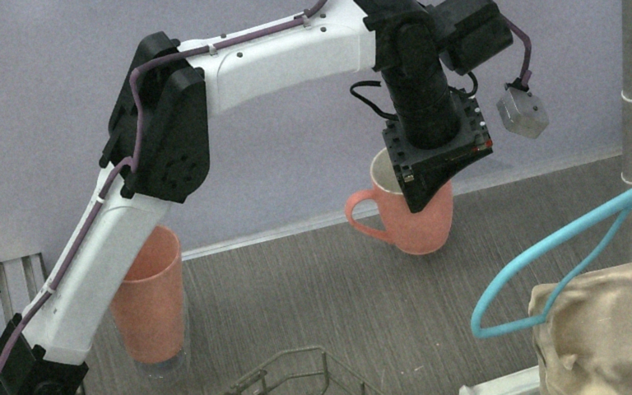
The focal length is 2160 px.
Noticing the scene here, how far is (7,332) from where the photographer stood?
2.06m

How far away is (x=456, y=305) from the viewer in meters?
2.26

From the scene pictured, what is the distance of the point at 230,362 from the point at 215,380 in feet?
0.10

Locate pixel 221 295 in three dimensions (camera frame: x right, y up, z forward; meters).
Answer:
(-0.101, -0.105, 2.311)

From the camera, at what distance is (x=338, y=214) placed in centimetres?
244.7

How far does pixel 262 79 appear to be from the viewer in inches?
77.52

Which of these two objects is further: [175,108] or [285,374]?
[285,374]

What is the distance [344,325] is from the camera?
7.401 ft

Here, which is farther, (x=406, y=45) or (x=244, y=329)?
(x=244, y=329)

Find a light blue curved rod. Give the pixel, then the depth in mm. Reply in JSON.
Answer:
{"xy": [621, 204], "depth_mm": 1652}

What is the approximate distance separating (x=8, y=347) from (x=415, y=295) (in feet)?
1.59

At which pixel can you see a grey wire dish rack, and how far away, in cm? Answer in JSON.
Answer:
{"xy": [261, 368], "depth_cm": 207.7}

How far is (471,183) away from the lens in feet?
8.07

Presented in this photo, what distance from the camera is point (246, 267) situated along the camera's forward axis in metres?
2.34

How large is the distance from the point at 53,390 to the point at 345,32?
438 mm

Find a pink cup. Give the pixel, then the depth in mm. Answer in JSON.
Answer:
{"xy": [166, 346], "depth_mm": 2172}

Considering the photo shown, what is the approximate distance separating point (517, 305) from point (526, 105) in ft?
0.77

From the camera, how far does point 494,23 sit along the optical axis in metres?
2.07

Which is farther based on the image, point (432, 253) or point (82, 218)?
point (432, 253)

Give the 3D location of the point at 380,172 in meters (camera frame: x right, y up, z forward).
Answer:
(0.068, 0.026, 2.266)
